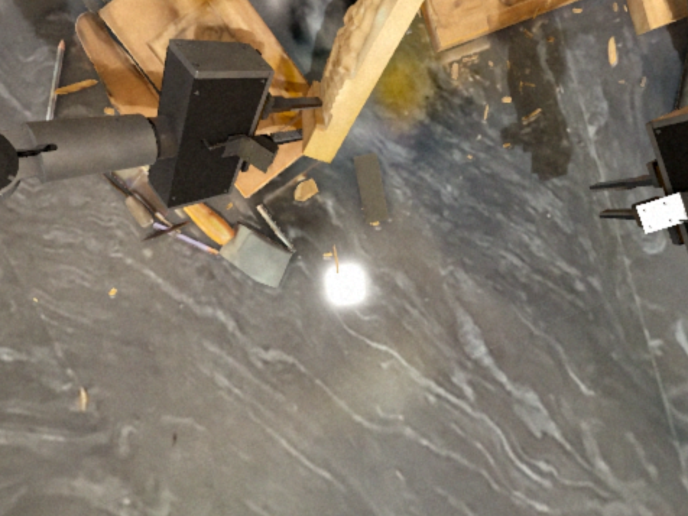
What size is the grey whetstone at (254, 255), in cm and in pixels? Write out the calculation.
True span ≈ 9.5 cm
Endpoints: (229, 241), (284, 272)
Apparent span = √((284 − 229)² + (272 − 241)²) = 63 px
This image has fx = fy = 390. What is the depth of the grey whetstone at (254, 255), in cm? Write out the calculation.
Depth = focal length × true span ÷ apparent span = 390 × 9.5 ÷ 63 = 58.8 cm
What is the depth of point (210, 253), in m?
0.60
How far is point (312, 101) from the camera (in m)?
0.45
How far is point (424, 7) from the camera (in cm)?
56.6
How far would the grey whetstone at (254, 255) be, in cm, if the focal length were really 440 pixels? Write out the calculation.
Depth = focal length × true span ÷ apparent span = 440 × 9.5 ÷ 63 = 66.3 cm
